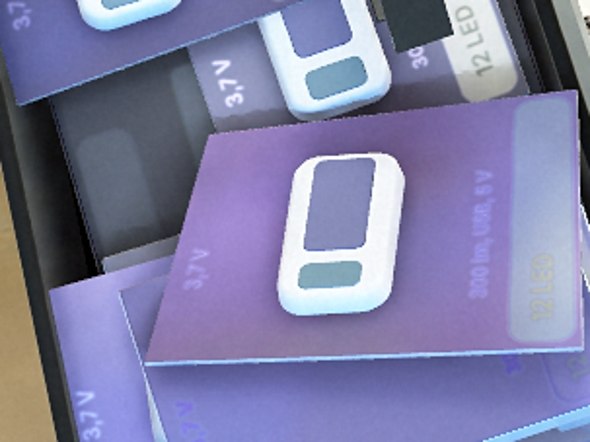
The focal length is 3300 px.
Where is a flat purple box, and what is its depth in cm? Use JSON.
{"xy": [322, 222], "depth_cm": 149.8}
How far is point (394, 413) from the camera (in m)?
1.492
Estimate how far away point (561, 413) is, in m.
1.485
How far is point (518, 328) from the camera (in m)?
1.456
